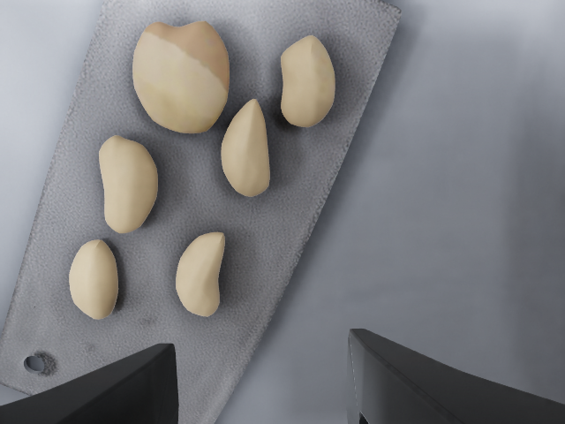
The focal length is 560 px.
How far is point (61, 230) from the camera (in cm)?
20.1
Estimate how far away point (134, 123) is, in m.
0.188
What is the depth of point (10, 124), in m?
0.196
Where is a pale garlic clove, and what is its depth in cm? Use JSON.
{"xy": [126, 179], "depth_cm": 17.9}
